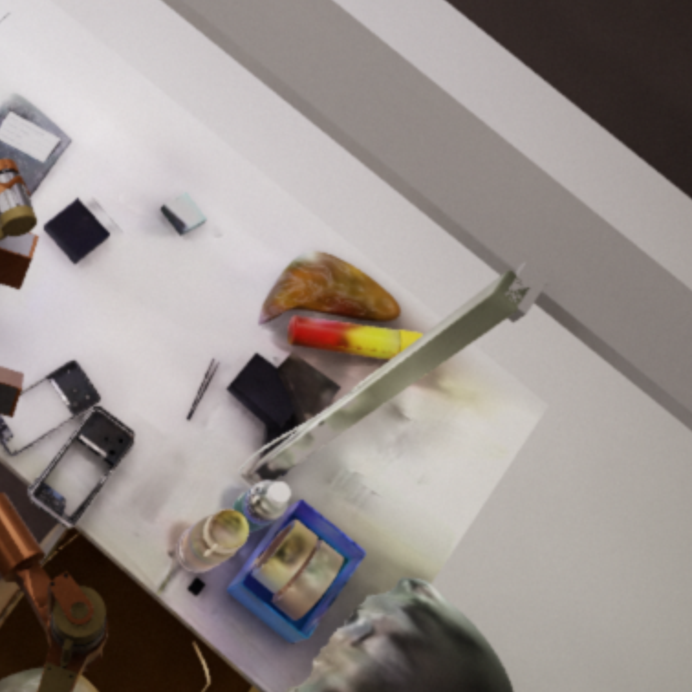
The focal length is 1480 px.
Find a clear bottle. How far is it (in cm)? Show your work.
Location: (216, 542)
Edges: (199, 522), (226, 559)
Apparent size = √((226 - 199)² + (559 - 522)²) = 46 px
Physical size ≈ 6.6 cm
Distance from the camera = focal length × physical size / apparent size = 1480 × 6.6 / 46 = 212.3 cm
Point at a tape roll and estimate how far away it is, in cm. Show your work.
Location: (288, 559)
Edges: (262, 583), (307, 528)
Apparent size = √((307 - 262)² + (583 - 528)²) = 71 px
Physical size ≈ 10.5 cm
Distance from the camera = focal length × physical size / apparent size = 1480 × 10.5 / 71 = 218.9 cm
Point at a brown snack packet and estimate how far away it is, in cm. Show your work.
Location: (319, 281)
Edges: (327, 254), (329, 314)
Apparent size = √((329 - 327)² + (314 - 254)²) = 60 px
Physical size ≈ 10.3 cm
Distance from the camera = focal length × physical size / apparent size = 1480 × 10.3 / 60 = 254.1 cm
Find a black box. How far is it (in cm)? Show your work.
Location: (79, 242)
Edges: (60, 211), (92, 250)
Apparent size = √((92 - 60)² + (250 - 211)²) = 50 px
Physical size ≈ 8.1 cm
Distance from the camera = focal length × physical size / apparent size = 1480 × 8.1 / 50 = 239.8 cm
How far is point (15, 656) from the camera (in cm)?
252.1
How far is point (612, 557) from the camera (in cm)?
242.6
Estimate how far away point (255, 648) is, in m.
2.228
